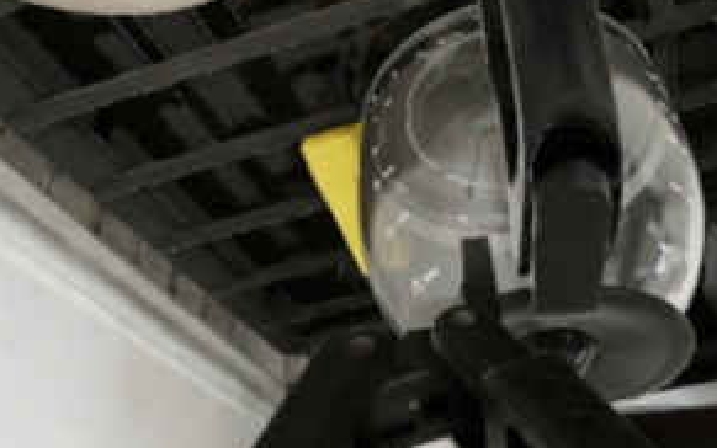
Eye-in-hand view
1. I need to know: is the point at [563, 156] over 8 centimeters from the camera?
yes
2. Depth comparison between the point at [75, 436] and the point at [301, 203]: which is farther?
the point at [75, 436]
3. depth of the point at [57, 242]
A rough figure will do.
46 centimeters
4. Looking at this photo, what's the depth of the point at [43, 77]? A rough figure will do.
37 centimeters
5. Please compute the straight-line distance between the point at [112, 284] and the point at [75, 436]. A rough figure will do.
10 centimeters
